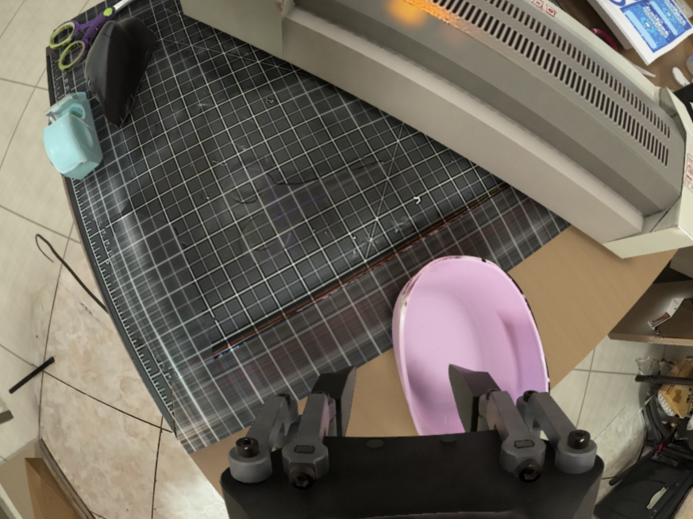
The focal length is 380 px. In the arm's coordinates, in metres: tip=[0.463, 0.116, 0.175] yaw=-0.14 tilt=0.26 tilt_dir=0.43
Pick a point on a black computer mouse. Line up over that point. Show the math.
Black computer mouse: pixel (117, 58)
Spot straight below the gripper: (369, 343)
Offset right in the picture: about -0.222 m
Offset up in the picture: about 0.213 m
Picture right, in the arm's axes = (cos(yaw), sin(yaw)) = (cos(-0.14), sin(-0.14)) = (0.990, -0.140)
Picture up, in the arm's axes = (-sin(yaw), cos(yaw)) = (0.140, 0.990)
Move = offset right * picture right + offset up * picture up = -0.222 * (0.990, -0.140) + 0.213 * (0.140, 0.990) = (-0.190, 0.242) m
Goal = tip + move = (0.463, 0.116) + (-0.190, 0.242) = (0.273, 0.358) m
Distance to move = sqrt((-0.190)^2 + 0.242^2) = 0.308 m
Already lined up (within 0.02 m)? 0.308 >= 0.02, so no
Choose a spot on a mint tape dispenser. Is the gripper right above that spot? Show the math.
Mint tape dispenser: pixel (78, 126)
Spot straight below the gripper: (369, 343)
Offset right in the picture: about -0.247 m
Offset up in the picture: about 0.154 m
Picture right, in the arm's axes = (cos(yaw), sin(yaw)) = (cos(-0.14), sin(-0.14)) = (0.990, -0.140)
Picture up, in the arm's axes = (-sin(yaw), cos(yaw)) = (0.140, 0.990)
Move = offset right * picture right + offset up * picture up = -0.247 * (0.990, -0.140) + 0.154 * (0.140, 0.990) = (-0.223, 0.187) m
Goal = tip + move = (0.463, 0.116) + (-0.223, 0.187) = (0.240, 0.303) m
Distance to move = sqrt((-0.223)^2 + 0.187^2) = 0.291 m
Lined up (within 0.02 m)? 0.291 >= 0.02, so no
